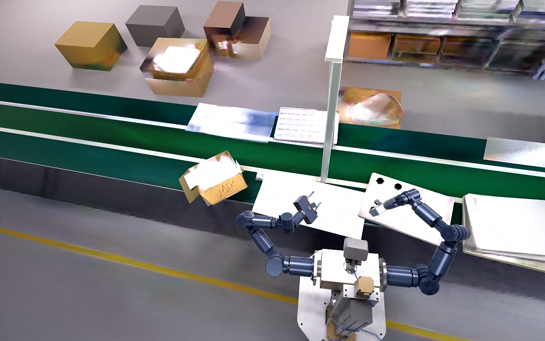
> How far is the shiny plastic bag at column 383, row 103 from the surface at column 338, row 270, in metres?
Approximately 1.57 m.
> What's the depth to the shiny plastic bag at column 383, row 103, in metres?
It's 2.52 m away.
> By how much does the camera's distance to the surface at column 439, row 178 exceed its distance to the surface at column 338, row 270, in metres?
0.48 m behind.
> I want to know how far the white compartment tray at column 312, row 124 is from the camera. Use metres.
About 2.35 m.
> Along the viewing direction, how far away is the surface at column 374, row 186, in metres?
The camera is 2.01 m from the surface at column 374, row 186.
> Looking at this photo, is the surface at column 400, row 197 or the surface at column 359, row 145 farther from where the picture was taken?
The surface at column 359, row 145 sits farther back.
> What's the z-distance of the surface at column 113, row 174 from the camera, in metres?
The surface at column 113, row 174 sits about 2.29 m away.
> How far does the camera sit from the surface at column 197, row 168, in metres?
2.05 m from the camera.
